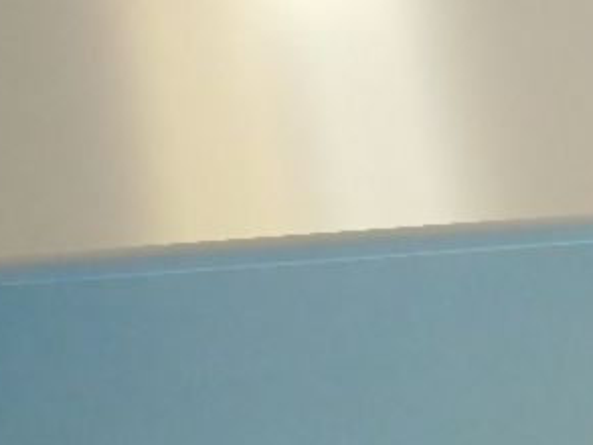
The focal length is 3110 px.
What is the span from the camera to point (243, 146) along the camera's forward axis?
0.874 metres

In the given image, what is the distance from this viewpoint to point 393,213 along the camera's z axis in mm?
864

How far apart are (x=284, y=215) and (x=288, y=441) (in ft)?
0.329

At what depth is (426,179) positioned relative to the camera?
87.2 centimetres

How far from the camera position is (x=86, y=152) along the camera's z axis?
0.868 m

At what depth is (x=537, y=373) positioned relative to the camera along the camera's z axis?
0.925 metres

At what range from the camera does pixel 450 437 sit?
94.5 cm

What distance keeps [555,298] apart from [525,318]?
0.038 ft

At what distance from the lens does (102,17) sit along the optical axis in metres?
0.898

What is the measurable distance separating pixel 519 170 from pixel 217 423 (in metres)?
0.122

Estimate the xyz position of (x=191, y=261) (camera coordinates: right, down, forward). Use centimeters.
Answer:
(-2.9, 1.1, 85.2)

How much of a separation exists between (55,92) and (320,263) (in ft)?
0.297

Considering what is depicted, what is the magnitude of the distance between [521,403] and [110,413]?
0.411ft

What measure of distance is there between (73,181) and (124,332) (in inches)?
1.87

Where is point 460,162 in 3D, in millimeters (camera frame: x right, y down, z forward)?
(46, -17, 876)

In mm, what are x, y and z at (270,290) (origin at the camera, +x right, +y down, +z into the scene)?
(-7, 19, 872)

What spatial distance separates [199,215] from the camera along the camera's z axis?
858 millimetres

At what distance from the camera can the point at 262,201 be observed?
0.863 metres
